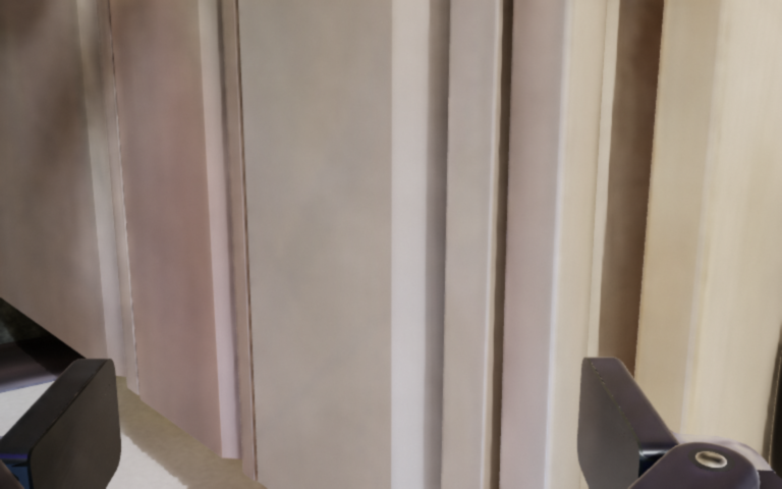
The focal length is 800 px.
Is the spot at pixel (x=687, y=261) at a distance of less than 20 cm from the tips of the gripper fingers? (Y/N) Y.
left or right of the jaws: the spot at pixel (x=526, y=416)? Right.
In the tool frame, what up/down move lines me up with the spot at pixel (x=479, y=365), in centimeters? Down 4.2 cm.
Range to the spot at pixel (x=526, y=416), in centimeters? About 26.4 cm.
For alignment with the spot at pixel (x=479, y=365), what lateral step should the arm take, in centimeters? Right 3.9 cm.
